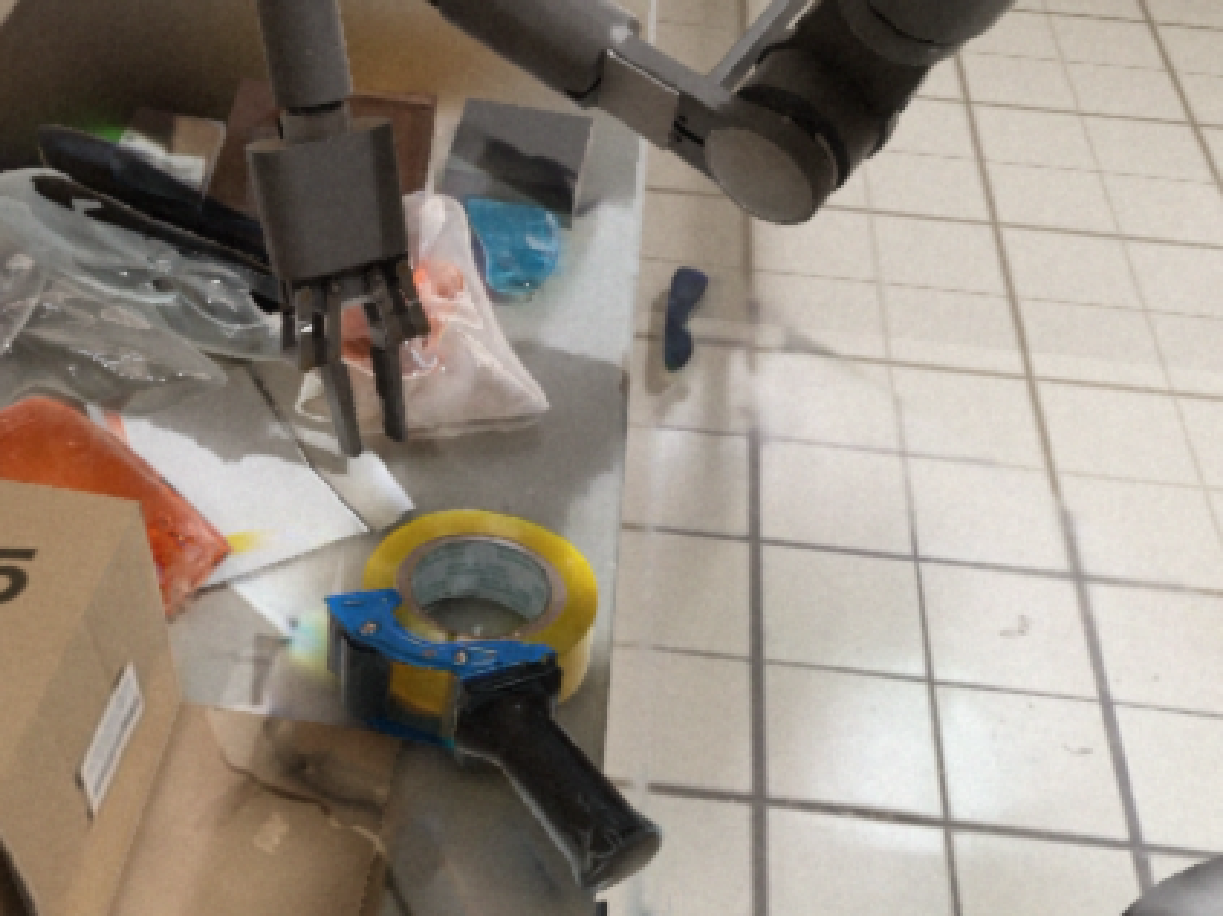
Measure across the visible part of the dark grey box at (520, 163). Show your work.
Actual size ~ 11.1 cm
Opposite edges: (448, 151), (583, 174)
Size in the image = sqrt((583 - 448)**2 + (174 - 151)**2) = 137 px
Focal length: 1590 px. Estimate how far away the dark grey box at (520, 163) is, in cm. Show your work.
Depth = focal length * actual size / size in the image = 1590 * 11.1 / 137 = 128.8 cm
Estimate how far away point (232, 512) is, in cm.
100.5
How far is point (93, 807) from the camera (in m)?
0.766
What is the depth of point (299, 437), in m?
1.062
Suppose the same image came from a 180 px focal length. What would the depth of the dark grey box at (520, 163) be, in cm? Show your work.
Depth = focal length * actual size / size in the image = 180 * 11.1 / 137 = 14.6 cm
